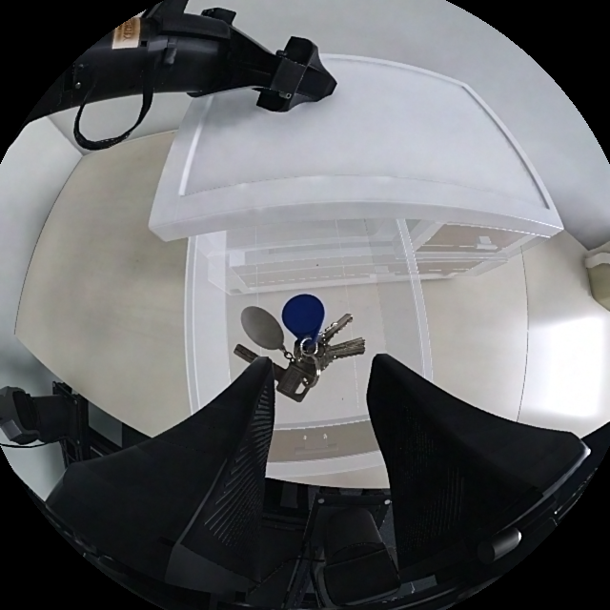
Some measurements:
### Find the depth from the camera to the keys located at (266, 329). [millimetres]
170 mm

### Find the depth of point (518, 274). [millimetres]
352 mm

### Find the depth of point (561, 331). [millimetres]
327 mm

